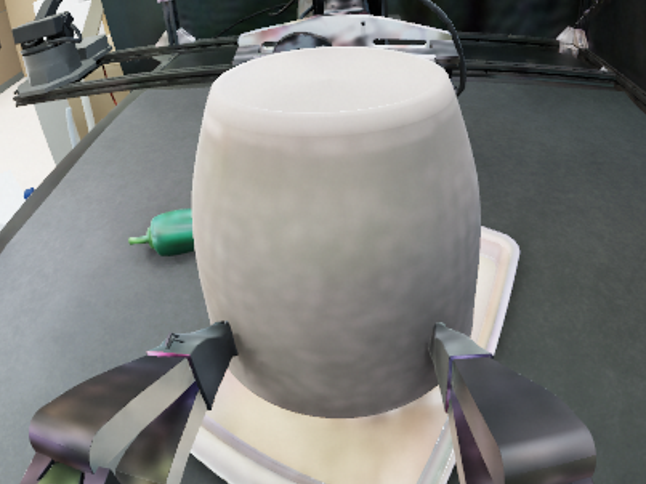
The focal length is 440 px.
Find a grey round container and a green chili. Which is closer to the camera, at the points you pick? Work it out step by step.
Grey round container: at (380, 210), depth ~ 11.7 cm
Green chili: at (173, 229), depth ~ 28.4 cm
Depths: 11.7 < 28.4
Closer to the camera: grey round container
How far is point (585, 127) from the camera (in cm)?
46.0
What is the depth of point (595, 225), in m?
0.32
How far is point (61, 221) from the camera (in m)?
0.33
